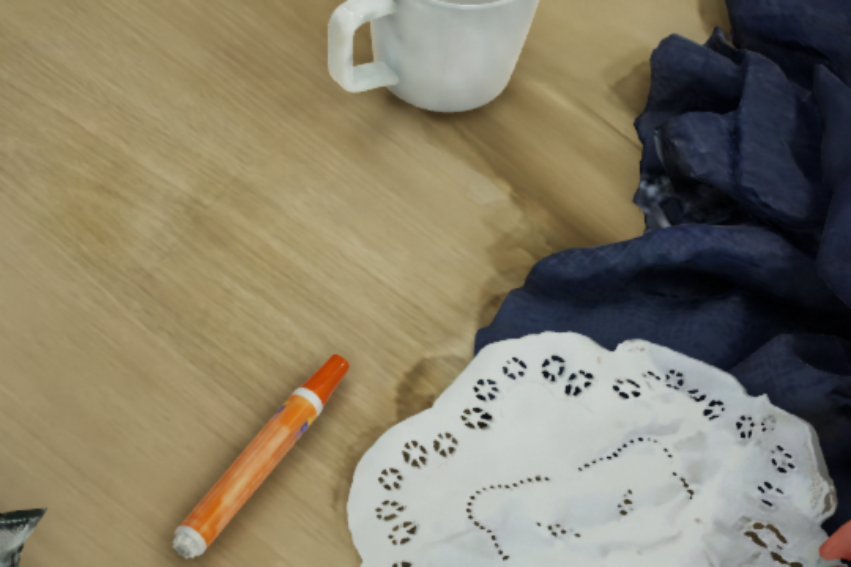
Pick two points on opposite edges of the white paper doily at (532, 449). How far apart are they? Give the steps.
True size ≈ 20.7 cm
Edge pixels: (368, 449), (821, 449)
Apparent size = 821 − 368 = 453 px
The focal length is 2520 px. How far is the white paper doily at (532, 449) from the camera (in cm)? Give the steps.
Distance = focal length × true size ÷ apparent size = 2520 × 20.7 ÷ 453 = 115.2 cm
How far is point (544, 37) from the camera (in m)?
1.367
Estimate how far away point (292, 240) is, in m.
1.261
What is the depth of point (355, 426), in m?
1.189
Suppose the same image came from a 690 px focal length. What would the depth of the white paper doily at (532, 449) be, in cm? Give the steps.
Distance = focal length × true size ÷ apparent size = 690 × 20.7 ÷ 453 = 31.5 cm
